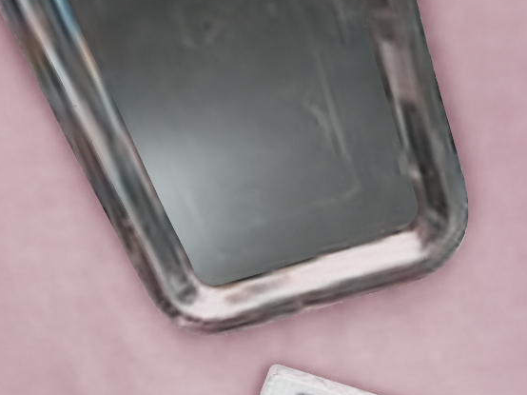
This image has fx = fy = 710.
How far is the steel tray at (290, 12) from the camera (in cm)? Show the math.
Actual size: about 18.9 cm
Edges: (47, 102), (417, 4)
Size in pixels = sqrt((417 - 47)^2 + (102 - 4)^2) = 383 px
Distance = focal length * actual size / size in pixels = 710 * 18.9 / 383 = 35.0 cm
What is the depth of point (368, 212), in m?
0.400
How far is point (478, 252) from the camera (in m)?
0.414
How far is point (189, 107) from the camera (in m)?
0.373
